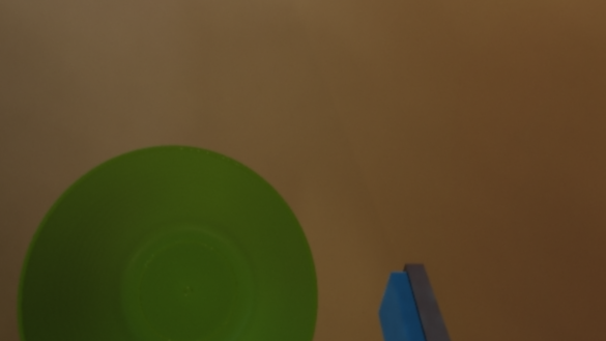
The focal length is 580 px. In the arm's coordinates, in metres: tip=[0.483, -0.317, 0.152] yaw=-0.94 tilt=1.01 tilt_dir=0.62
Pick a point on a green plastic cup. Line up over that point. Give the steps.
Green plastic cup: pixel (120, 284)
Where the gripper would land: (189, 291)
Gap right in the picture ≈ -0.027 m
Gap up in the picture ≈ 0.002 m
Picture right, in the arm's axes = (cos(yaw), sin(yaw)) = (cos(-0.94), sin(-0.94)) = (0.590, -0.808)
Picture up, in the arm's axes = (-sin(yaw), cos(yaw)) = (0.808, 0.590)
Move = gap right × picture right + gap up × picture up = -0.027 × (0.590, -0.808) + 0.002 × (0.808, 0.590) = (-0.014, 0.023) m
Goal = tip + move = (0.483, -0.317) + (-0.014, 0.023) = (0.469, -0.294) m
Distance to move = √((-0.014)² + 0.023²) = 0.027 m
Lined up already (within 0.02 m)? 0.027 ≥ 0.02, so no
